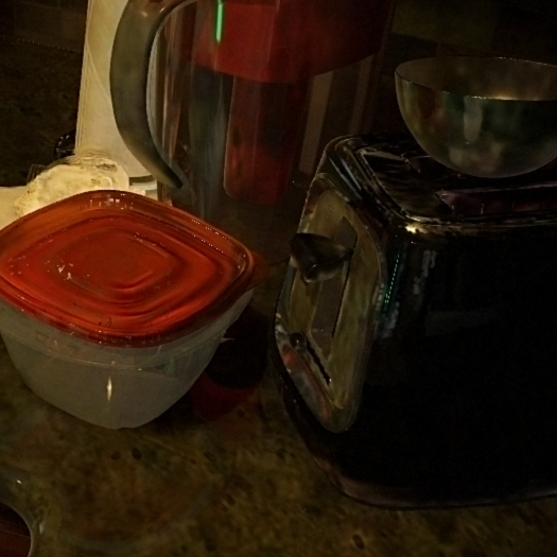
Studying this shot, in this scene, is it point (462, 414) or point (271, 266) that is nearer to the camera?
point (462, 414)

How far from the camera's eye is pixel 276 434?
2.672 ft

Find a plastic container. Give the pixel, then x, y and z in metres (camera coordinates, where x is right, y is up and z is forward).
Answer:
(190, 270), at (-0.058, 0.006, 0.800)

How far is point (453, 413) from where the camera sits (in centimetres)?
73.9

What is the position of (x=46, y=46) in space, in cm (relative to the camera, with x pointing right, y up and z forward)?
(-25.0, 25.0, 131.2)

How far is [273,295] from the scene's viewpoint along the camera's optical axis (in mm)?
956

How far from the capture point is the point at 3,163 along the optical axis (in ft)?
3.542

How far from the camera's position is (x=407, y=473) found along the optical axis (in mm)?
751

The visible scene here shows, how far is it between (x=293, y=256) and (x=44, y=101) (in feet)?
1.729

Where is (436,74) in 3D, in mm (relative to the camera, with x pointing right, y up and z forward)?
(103, 132, 796)

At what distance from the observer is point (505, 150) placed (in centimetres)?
70.8

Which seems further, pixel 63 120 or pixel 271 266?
pixel 63 120

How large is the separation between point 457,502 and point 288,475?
0.108 meters

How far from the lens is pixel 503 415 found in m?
0.749

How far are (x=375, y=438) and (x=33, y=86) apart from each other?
25.13 inches

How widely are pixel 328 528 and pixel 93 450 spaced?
0.515 feet

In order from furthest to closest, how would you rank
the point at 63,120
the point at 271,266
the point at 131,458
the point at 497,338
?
the point at 63,120 > the point at 271,266 > the point at 131,458 > the point at 497,338

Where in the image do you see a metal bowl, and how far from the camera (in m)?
[452, 100], 0.698 m

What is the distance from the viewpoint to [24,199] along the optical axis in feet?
3.264
